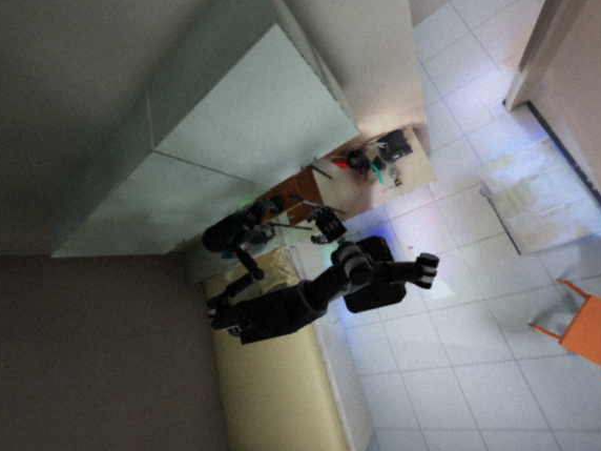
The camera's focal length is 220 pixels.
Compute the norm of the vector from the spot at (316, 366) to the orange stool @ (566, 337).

6 ft

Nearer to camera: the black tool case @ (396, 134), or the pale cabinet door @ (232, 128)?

the pale cabinet door

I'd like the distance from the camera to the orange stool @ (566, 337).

4 ft

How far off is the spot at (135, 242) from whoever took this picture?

5 ft

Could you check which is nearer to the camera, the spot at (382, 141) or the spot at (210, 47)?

the spot at (210, 47)

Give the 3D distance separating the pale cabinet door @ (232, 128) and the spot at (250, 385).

8 ft

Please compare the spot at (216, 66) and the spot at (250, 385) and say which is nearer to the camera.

the spot at (216, 66)

